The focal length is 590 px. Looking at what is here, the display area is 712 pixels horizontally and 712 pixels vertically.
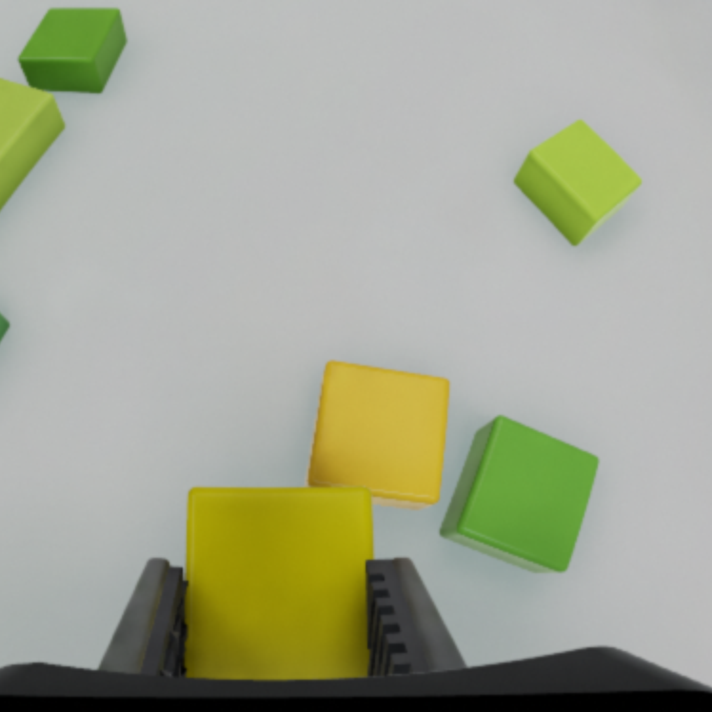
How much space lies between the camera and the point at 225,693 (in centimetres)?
1.5

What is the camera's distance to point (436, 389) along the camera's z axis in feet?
0.435

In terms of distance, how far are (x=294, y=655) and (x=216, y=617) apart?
1.3 centimetres

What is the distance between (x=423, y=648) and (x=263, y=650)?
2.6cm

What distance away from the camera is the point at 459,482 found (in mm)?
140

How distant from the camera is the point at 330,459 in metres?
0.124

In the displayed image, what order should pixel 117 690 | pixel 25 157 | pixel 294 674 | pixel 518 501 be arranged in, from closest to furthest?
1. pixel 117 690
2. pixel 294 674
3. pixel 518 501
4. pixel 25 157

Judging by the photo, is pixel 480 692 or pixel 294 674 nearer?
pixel 480 692

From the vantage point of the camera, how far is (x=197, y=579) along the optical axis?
0.082 meters

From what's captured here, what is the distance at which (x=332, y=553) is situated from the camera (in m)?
0.087

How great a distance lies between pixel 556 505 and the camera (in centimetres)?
12.7

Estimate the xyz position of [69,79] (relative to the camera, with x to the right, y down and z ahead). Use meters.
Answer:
(-0.092, -0.091, 0.163)

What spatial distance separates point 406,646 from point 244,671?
0.027 metres

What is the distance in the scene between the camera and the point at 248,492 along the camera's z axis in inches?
3.48

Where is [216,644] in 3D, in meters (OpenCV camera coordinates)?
(-0.019, 0.043, 0.079)

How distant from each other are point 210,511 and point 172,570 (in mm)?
11

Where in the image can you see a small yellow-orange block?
(368,448)

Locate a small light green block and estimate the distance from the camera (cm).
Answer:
[585, 198], 15.9 cm

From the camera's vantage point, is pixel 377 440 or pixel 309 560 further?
pixel 377 440
